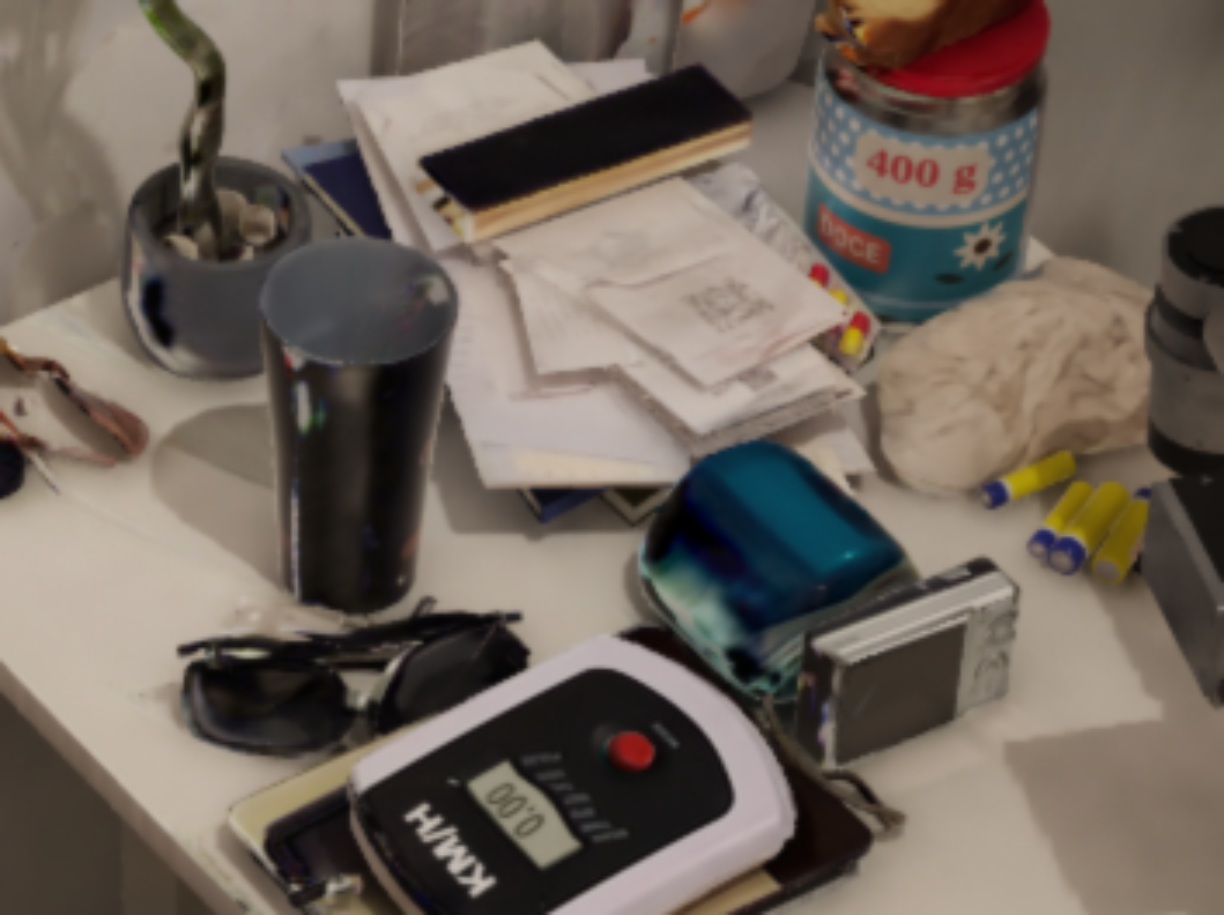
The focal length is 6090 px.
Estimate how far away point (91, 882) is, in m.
2.834
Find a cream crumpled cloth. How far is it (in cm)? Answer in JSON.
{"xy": [1062, 330], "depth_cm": 249.2}
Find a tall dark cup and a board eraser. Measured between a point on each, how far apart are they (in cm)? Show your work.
Tall dark cup: at (358, 483), depth ~ 234.9 cm
Board eraser: at (549, 161), depth ~ 249.8 cm
Gap across the image ~ 15.8 cm
Depth gap = 249.8 - 234.9 = 14.9 cm
Straight-line distance = sqrt(gap across the image**2 + depth gap**2) = sqrt(15.8**2 + 14.9**2) = 21.7 cm
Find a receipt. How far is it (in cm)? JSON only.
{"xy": [722, 272], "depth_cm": 246.8}
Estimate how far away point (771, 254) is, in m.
2.477
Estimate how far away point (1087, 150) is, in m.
3.005
